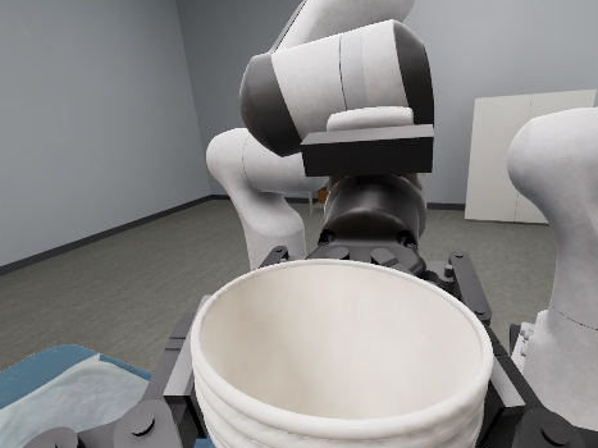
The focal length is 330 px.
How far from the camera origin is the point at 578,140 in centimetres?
33.8

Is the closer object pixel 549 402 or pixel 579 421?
pixel 579 421

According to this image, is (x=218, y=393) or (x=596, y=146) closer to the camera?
(x=218, y=393)

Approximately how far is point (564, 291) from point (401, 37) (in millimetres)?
366

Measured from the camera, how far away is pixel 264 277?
0.369 feet

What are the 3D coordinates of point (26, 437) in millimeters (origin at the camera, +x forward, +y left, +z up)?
(475, 376, -296)

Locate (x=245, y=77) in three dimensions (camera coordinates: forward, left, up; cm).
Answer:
(32.2, 4.9, 13.6)

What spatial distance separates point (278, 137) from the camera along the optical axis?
326 mm

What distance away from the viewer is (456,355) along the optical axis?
0.083 metres

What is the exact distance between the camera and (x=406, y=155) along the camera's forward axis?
222 millimetres

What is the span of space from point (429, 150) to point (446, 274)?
0.081 meters

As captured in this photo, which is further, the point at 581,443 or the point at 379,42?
the point at 379,42

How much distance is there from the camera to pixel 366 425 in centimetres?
5.2

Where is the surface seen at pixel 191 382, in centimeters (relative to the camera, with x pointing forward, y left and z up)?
(8.5, 2.7, -4.0)

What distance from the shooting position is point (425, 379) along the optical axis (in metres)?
0.097

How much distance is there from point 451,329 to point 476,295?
0.106 m

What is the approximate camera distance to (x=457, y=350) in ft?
0.273

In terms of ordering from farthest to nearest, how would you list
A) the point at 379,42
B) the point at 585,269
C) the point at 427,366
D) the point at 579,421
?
1. the point at 579,421
2. the point at 585,269
3. the point at 379,42
4. the point at 427,366

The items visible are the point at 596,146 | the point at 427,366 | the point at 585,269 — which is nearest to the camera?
the point at 427,366

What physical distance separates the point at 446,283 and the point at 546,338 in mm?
357

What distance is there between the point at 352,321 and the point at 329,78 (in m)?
0.231

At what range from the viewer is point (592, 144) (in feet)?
1.085

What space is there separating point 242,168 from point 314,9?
25.0 centimetres
